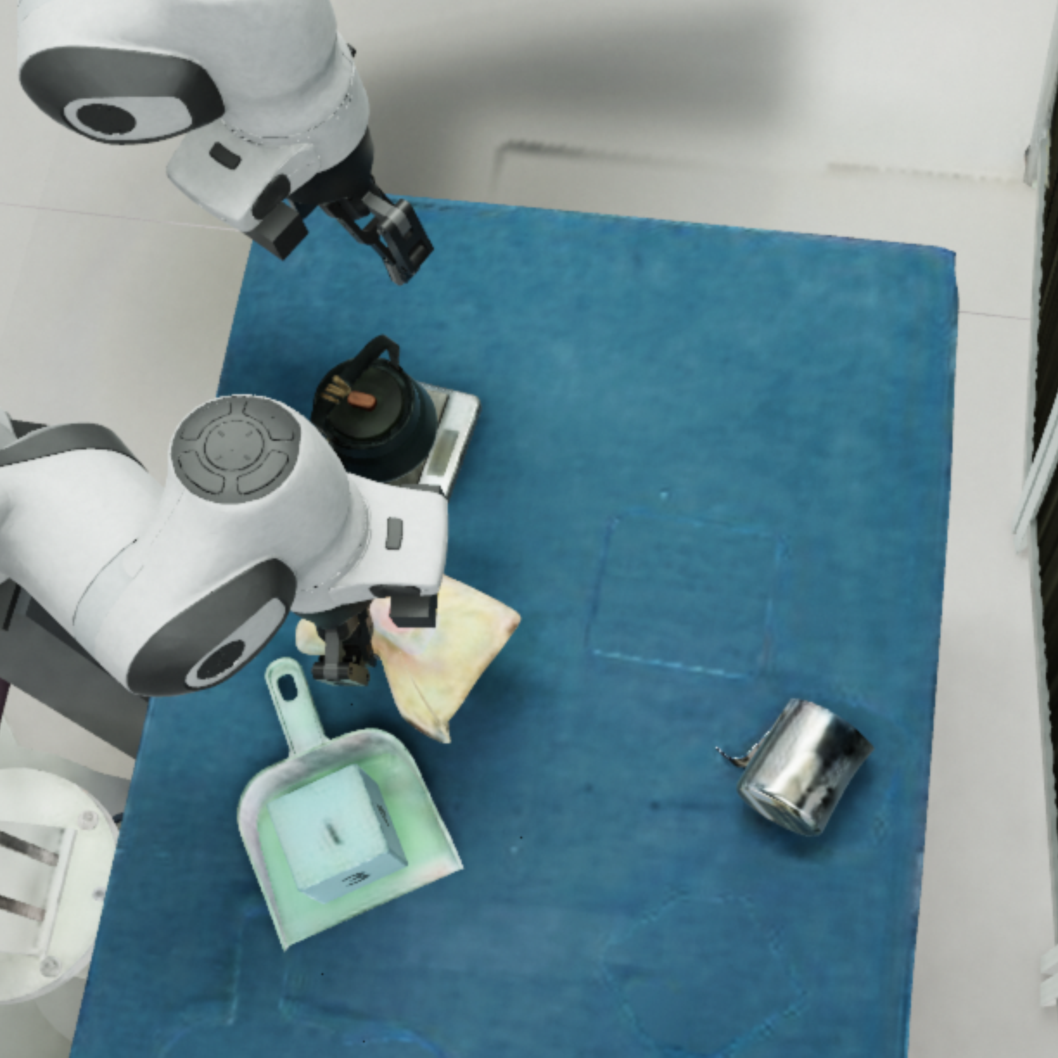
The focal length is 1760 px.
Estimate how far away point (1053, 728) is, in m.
1.921
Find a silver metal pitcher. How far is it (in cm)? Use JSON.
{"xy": [799, 797], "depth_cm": 124.6}
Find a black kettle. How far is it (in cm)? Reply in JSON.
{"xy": [400, 458], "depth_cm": 135.9}
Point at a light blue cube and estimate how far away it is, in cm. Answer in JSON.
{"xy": [324, 816], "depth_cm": 124.2}
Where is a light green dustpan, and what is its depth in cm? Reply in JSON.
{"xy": [298, 922], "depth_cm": 128.7}
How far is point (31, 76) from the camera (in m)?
0.987
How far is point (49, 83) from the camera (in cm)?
98.4
